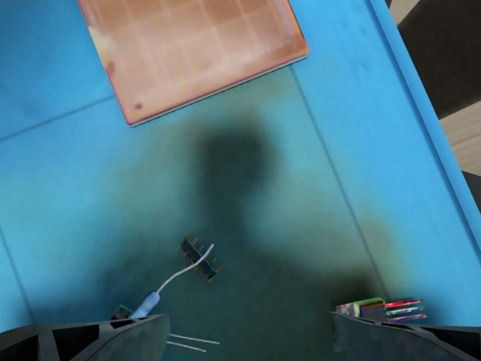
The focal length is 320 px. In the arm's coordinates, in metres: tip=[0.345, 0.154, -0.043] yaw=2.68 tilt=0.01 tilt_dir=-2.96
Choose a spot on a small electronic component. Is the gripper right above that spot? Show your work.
Small electronic component: at (380, 314)
Where the gripper would land: (245, 318)
Offset right in the picture ≈ 0.044 m
Offset up in the picture ≈ 0.004 m
Picture right, in the arm's axes = (cos(yaw), sin(yaw)) = (cos(2.68), sin(2.68)) = (-0.895, 0.445)
Picture up, in the arm's axes = (-sin(yaw), cos(yaw)) = (-0.445, -0.895)
Move = offset right × picture right + offset up × picture up = 0.044 × (-0.895, 0.445) + 0.004 × (-0.445, -0.895) = (-0.041, 0.016) m
Goal = tip + move = (0.345, 0.154) + (-0.041, 0.016) = (0.304, 0.170) m
Distance to move = √((-0.041)² + 0.016²) = 0.044 m
Lined up (within 0.02 m)? 0.044 ≥ 0.02, so no
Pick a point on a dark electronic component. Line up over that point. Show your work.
Dark electronic component: at (190, 251)
Where the gripper would land: (245, 318)
Offset right in the picture ≈ -0.020 m
Offset up in the picture ≈ 0.024 m
Picture right, in the arm's axes = (cos(yaw), sin(yaw)) = (cos(2.68), sin(2.68)) = (-0.895, 0.445)
Picture up, in the arm's axes = (-sin(yaw), cos(yaw)) = (-0.445, -0.895)
Move = offset right × picture right + offset up × picture up = -0.020 × (-0.895, 0.445) + 0.024 × (-0.445, -0.895) = (0.007, -0.030) m
Goal = tip + move = (0.345, 0.154) + (0.007, -0.030) = (0.352, 0.124) m
Distance to move = √(0.007² + (-0.030)²) = 0.031 m
Lined up to begin with (within 0.02 m)? 0.031 ≥ 0.02, so no
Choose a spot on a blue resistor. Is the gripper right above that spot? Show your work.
Blue resistor: at (153, 300)
Where the gripper would land: (245, 318)
Offset right in the picture ≈ -0.030 m
Offset up in the picture ≈ 0.009 m
Picture right, in the arm's axes = (cos(yaw), sin(yaw)) = (cos(2.68), sin(2.68)) = (-0.895, 0.445)
Picture up, in the arm's axes = (-sin(yaw), cos(yaw)) = (-0.445, -0.895)
Move = offset right × picture right + offset up × picture up = -0.030 × (-0.895, 0.445) + 0.009 × (-0.445, -0.895) = (0.023, -0.021) m
Goal = tip + move = (0.345, 0.154) + (0.023, -0.021) = (0.368, 0.133) m
Distance to move = √(0.023² + (-0.021)²) = 0.031 m
Lined up (within 0.02 m)? 0.031 ≥ 0.02, so no
